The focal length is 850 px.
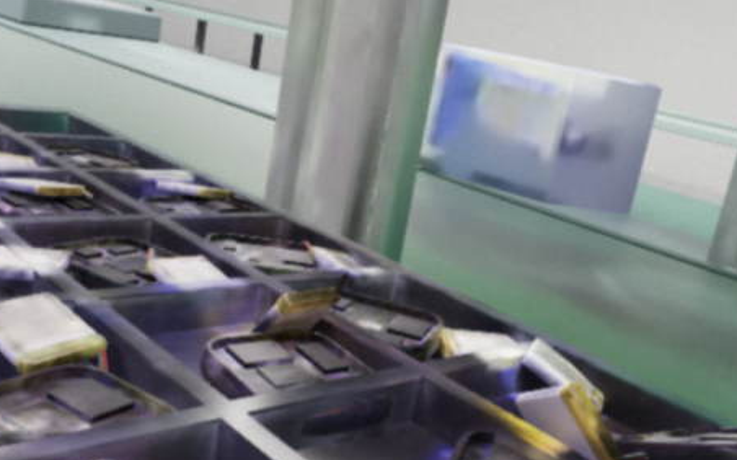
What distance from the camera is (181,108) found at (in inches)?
39.31

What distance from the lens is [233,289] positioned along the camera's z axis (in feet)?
0.822

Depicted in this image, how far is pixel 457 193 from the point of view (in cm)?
78.7

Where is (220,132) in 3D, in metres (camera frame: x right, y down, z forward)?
(-0.149, -0.098, 0.878)

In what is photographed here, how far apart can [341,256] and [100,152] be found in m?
0.169

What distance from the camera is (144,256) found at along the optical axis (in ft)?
0.921

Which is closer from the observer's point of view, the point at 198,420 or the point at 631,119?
the point at 198,420

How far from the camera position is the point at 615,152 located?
0.798 metres

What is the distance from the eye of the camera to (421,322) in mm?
260

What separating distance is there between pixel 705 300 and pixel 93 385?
472 mm

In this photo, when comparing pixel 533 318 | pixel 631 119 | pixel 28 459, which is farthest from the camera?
pixel 631 119

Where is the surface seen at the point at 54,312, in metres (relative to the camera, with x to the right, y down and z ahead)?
(-0.074, 0.020, 0.205)

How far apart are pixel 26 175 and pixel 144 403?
0.192 meters

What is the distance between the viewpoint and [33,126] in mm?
479

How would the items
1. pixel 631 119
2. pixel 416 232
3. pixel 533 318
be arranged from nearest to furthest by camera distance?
pixel 533 318 < pixel 416 232 < pixel 631 119

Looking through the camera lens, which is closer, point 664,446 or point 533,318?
point 664,446

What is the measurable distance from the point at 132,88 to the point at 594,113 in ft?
1.946

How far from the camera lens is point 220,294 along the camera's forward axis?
24.8 cm

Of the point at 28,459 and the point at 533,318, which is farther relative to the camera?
the point at 533,318

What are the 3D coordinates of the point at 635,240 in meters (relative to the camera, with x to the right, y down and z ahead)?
(0.225, 0.009, 0.704)

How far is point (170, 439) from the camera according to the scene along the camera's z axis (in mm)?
164

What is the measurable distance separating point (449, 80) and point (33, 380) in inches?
27.68

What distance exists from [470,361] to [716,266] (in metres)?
0.502
